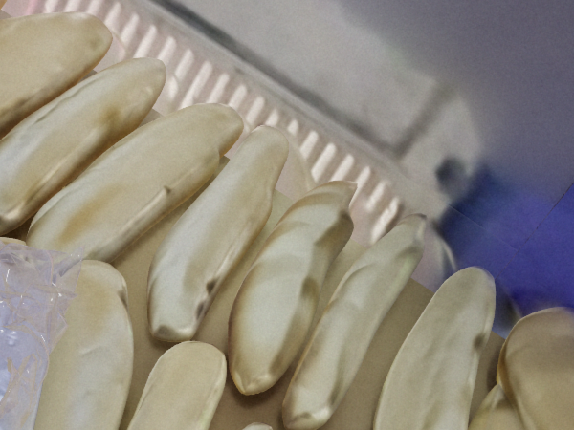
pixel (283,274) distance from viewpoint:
94.4 cm
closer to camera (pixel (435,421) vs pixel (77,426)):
pixel (77,426)
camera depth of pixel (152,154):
102.7 cm
